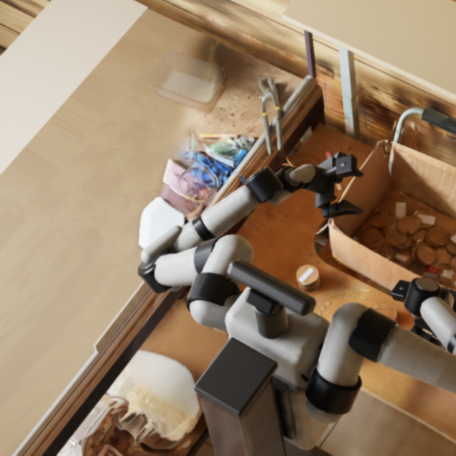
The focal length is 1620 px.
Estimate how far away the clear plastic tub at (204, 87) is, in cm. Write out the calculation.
Physical size ≈ 17.5 cm
Edge pixels: (154, 69), (223, 93)
Size in pixels = √((223 - 154)² + (93 - 69)²) = 73 px
Depth = focal length × physical size / size in pixels = 1620 × 17.5 / 73 = 388.4 cm
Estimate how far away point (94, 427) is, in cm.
411.2
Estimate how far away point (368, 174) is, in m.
3.754
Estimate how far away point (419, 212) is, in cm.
384.0
